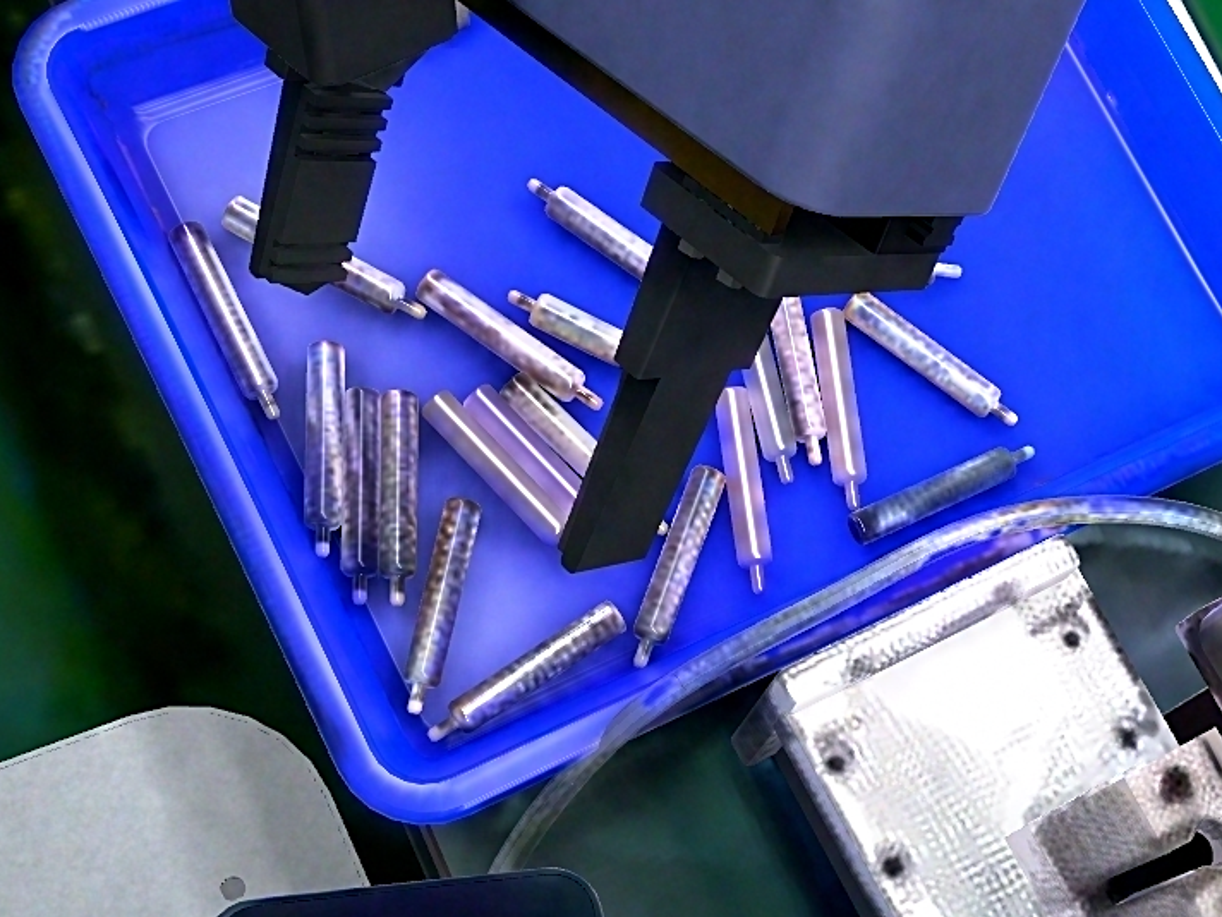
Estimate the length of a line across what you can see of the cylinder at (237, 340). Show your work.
Real span ≈ 6.6 cm
Edge pixels: (181, 223), (275, 418)
Apparent span = √((275 − 181)² + (418 − 223)²) = 216 px
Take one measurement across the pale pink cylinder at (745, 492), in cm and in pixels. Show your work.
Real span ≈ 6.5 cm
Edge pixels: (730, 386), (760, 594)
Apparent span = √((760 − 730)² + (594 − 386)²) = 210 px
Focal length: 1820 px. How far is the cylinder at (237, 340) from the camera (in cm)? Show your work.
Depth = focal length × real span / apparent span = 1820 × 6.6 / 216 = 55.6 cm
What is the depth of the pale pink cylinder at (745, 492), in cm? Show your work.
Depth = focal length × real span / apparent span = 1820 × 6.5 / 210 = 56.3 cm
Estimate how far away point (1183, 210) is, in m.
0.612
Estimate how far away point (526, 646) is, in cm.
53.6
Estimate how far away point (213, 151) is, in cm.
55.7
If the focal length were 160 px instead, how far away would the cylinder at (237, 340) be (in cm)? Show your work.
Depth = focal length × real span / apparent span = 160 × 6.6 / 216 = 4.9 cm
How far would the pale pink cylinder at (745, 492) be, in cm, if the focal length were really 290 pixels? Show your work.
Depth = focal length × real span / apparent span = 290 × 6.5 / 210 = 9.0 cm
